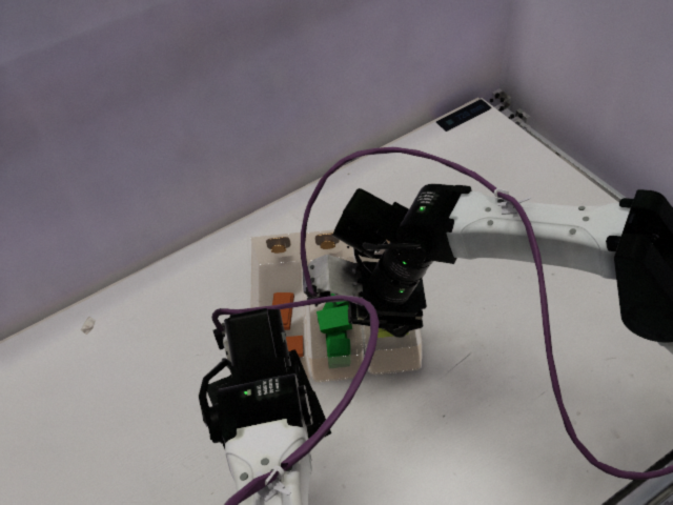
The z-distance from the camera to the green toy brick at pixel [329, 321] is 109 cm.
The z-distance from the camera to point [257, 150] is 123 cm.
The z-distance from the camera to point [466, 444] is 99 cm.
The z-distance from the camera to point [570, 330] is 109 cm.
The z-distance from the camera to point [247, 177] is 126 cm.
